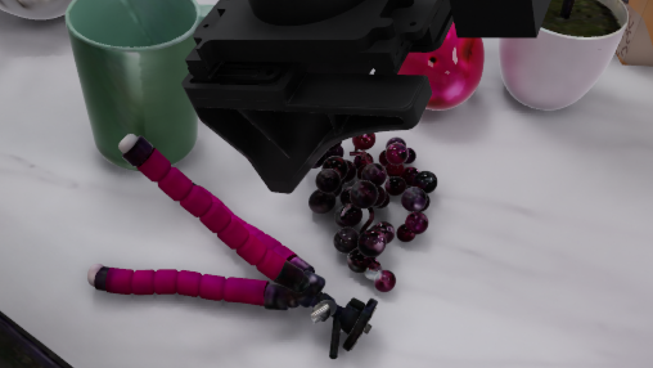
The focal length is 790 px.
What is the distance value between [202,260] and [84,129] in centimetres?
16.3

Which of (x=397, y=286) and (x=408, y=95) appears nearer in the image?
(x=408, y=95)

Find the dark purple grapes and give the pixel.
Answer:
(363, 247)

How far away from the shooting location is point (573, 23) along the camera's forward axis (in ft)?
2.054

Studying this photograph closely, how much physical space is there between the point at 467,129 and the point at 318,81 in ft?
1.151

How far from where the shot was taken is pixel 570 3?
0.620m

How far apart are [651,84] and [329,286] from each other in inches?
15.13

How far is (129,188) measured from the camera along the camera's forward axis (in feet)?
1.828

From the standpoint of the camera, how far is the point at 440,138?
62.6 centimetres

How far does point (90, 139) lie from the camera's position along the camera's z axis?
1.942 feet

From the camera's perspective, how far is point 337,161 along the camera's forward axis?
0.541m

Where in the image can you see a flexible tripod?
[253, 245]

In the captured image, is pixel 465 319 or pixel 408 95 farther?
pixel 465 319

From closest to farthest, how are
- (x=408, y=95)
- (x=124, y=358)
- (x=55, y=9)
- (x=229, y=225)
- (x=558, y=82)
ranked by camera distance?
(x=408, y=95), (x=229, y=225), (x=124, y=358), (x=558, y=82), (x=55, y=9)

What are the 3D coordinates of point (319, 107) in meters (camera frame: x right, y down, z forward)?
(-0.003, -0.029, 0.295)

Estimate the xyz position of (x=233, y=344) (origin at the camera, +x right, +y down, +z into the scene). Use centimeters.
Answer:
(-5.6, 9.6, 46.9)

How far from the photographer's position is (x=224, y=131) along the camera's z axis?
34.5 cm

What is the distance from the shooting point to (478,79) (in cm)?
62.1

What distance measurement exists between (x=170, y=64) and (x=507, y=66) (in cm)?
28.5
